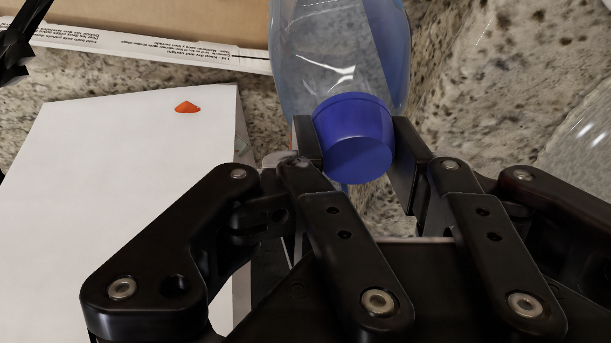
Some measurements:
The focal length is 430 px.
Along the gripper's pointing direction, the woven placemat at (602, 89) lies ahead of the fingertips by 175 millimeters.
Measured left/right from the fingertips, the woven placemat at (602, 89) sits 236 millimeters to the right.
